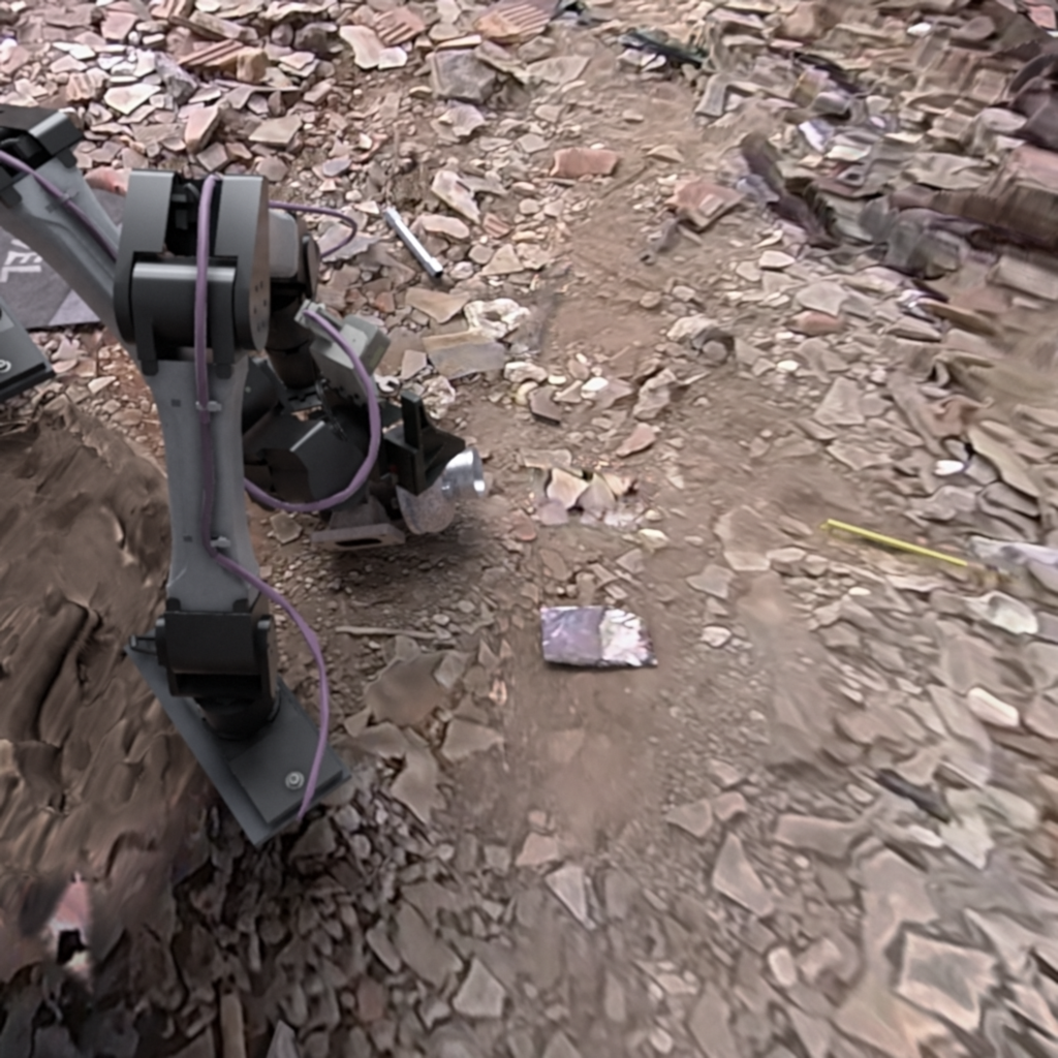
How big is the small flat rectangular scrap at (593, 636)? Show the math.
True size ≈ 11.7 cm
Endpoints: (542, 638), (650, 634)
Apparent size = √((650 − 542)² + (638 − 634)²) = 108 px
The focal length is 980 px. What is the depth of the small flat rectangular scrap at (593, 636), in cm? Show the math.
Depth = focal length × true size / apparent size = 980 × 11.7 / 108 = 106.2 cm
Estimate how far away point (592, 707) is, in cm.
101.0
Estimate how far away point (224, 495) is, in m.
0.72
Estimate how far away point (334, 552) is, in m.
1.07
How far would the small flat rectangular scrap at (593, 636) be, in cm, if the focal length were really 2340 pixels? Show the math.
Depth = focal length × true size / apparent size = 2340 × 11.7 / 108 = 253.5 cm
